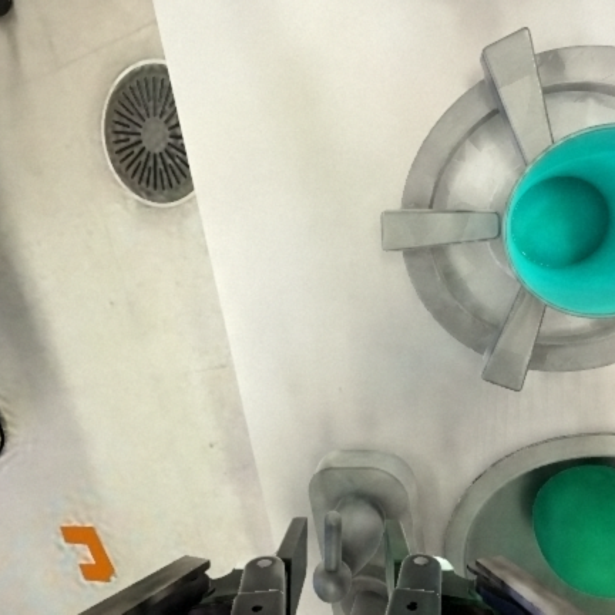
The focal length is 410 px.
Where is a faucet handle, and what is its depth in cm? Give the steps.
Pixel: (359, 543)
Opposite edges: (339, 600), (360, 492)
Size in the image = sqrt((360 - 339)^2 + (600 - 492)^2) = 110 px
Real size: about 5.1 cm
Distance = focal length * real size / size in the image = 410 * 5.1 / 110 = 19.0 cm
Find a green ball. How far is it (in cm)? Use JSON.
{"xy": [602, 541], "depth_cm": 20.7}
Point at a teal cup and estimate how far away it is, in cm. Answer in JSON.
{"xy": [608, 208], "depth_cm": 16.0}
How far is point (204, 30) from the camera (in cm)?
20.8
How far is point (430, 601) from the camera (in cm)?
9.6
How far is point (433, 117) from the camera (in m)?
0.186
